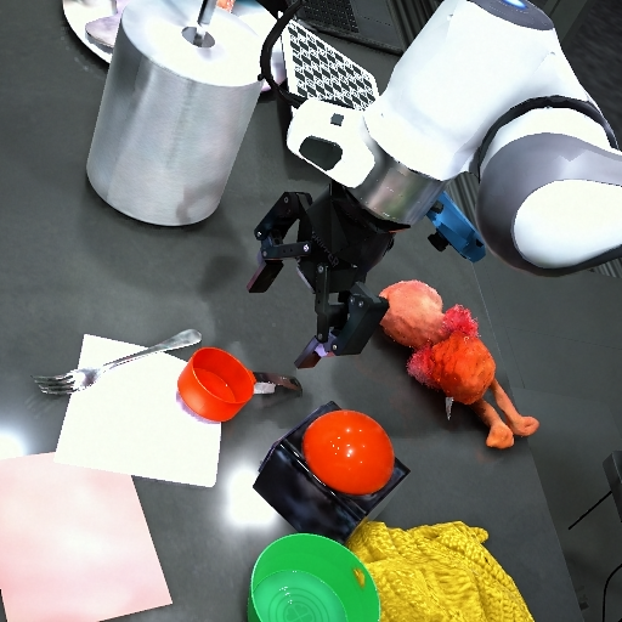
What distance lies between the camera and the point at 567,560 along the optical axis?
2.25 metres

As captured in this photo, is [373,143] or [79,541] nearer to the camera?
[373,143]

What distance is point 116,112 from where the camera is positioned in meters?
1.04

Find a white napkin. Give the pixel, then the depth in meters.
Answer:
(117, 413), 0.922 meters

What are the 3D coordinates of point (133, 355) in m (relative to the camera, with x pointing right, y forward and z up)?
(-0.184, 0.972, -0.046)

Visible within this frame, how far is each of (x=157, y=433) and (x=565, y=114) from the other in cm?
49.4

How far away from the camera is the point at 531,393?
8.585ft

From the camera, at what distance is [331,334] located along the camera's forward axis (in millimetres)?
793

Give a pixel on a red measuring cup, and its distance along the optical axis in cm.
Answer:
(207, 394), 92.2 cm

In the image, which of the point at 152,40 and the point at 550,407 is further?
the point at 550,407

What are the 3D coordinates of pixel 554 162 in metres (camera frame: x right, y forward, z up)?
(0.156, 0.604, 0.096)

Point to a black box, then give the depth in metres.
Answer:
(324, 457), 0.854 metres

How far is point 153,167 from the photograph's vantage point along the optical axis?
1.06 metres

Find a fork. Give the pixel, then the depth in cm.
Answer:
(91,375), 93.9 cm

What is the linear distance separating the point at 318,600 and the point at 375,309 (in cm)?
28.6

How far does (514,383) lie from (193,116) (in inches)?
70.76

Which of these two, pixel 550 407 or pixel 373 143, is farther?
pixel 550 407

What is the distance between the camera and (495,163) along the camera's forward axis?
0.63 m

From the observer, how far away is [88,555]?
810mm

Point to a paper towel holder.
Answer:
(199, 35)

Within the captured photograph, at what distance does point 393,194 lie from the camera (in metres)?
0.71

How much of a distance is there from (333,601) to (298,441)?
0.490ft
